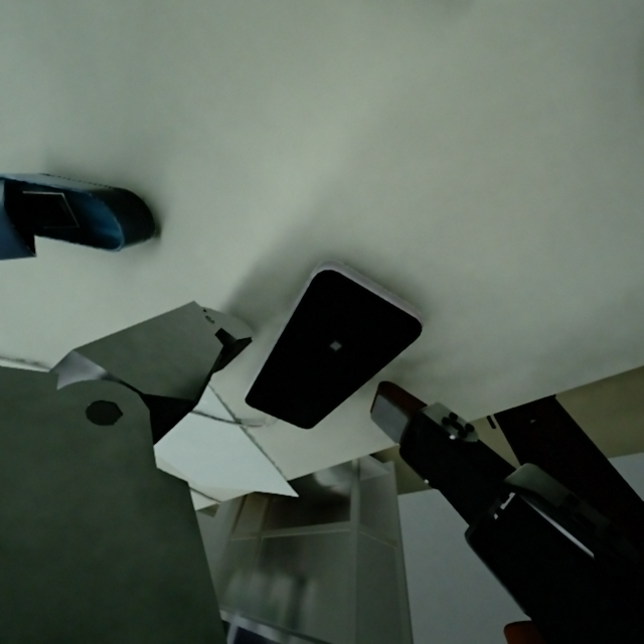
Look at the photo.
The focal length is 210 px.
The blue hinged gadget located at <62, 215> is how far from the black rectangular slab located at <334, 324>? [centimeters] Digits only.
15.8
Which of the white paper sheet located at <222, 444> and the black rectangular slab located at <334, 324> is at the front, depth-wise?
black rectangular slab
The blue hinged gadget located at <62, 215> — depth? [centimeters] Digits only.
11.4
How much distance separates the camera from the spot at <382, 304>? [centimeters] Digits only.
11.1
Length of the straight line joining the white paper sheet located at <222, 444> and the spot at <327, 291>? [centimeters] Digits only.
28.2
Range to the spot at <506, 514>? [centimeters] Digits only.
8.7
